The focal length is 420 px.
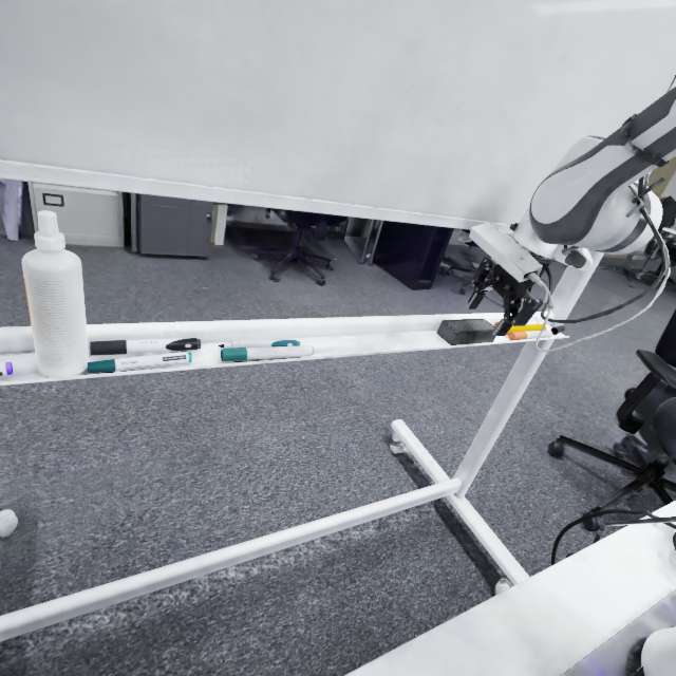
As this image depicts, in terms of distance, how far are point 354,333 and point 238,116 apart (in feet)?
1.31

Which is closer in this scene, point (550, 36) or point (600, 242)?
point (600, 242)

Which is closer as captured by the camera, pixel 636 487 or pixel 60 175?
pixel 60 175

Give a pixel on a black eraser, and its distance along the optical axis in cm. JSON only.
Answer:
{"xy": [459, 330], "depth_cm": 80.7}

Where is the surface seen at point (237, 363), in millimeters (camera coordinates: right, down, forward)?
(-143, 37, 591)

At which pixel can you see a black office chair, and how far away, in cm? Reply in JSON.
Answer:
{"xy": [645, 479], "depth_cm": 161.3}

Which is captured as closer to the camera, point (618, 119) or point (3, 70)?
point (3, 70)

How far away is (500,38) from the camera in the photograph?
0.58m

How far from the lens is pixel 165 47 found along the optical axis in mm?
419

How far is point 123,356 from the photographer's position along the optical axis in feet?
1.81

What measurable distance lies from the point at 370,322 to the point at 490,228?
259mm

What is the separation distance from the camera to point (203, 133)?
47.5 cm

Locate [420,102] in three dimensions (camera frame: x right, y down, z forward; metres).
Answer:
(0.115, -0.325, 0.575)

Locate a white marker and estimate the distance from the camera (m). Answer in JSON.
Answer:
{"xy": [287, 352], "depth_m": 0.628}

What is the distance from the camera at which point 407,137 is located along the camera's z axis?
593mm

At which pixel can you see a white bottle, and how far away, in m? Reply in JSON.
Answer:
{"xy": [52, 345], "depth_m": 0.466}

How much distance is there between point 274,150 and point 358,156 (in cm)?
12.3

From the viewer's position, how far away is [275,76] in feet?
1.57

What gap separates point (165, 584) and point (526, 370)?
1.02m

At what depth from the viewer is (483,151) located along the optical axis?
0.67 m

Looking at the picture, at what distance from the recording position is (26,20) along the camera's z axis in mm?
367
